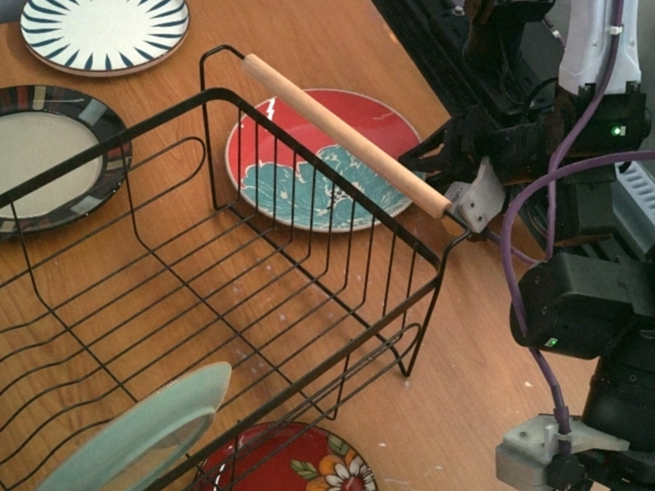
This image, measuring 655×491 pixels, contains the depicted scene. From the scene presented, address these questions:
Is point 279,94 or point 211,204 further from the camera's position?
point 211,204

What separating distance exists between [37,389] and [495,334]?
434mm

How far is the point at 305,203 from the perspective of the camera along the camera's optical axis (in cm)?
116.9

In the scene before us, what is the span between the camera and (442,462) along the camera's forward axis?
0.986 metres

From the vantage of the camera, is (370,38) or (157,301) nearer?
(157,301)

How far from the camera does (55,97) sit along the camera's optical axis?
1.238m

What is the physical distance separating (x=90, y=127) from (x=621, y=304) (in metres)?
0.677

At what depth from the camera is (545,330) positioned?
29.32 inches

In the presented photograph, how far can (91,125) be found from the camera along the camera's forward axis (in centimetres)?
121.8

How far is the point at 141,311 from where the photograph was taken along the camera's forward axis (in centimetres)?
104.5

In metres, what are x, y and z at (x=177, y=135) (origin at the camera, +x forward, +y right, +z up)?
(1.241, -0.166, 0.122)

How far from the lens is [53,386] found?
39.97 inches

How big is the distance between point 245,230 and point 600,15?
1.356 feet

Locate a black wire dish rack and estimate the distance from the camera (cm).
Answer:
(318, 118), 98.2 cm

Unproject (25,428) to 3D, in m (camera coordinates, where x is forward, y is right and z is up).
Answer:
(0.985, -0.267, -0.161)

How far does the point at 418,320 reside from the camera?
3.577ft

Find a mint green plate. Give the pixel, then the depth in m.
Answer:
[154, 423], 0.776 m

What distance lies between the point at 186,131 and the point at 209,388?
493mm
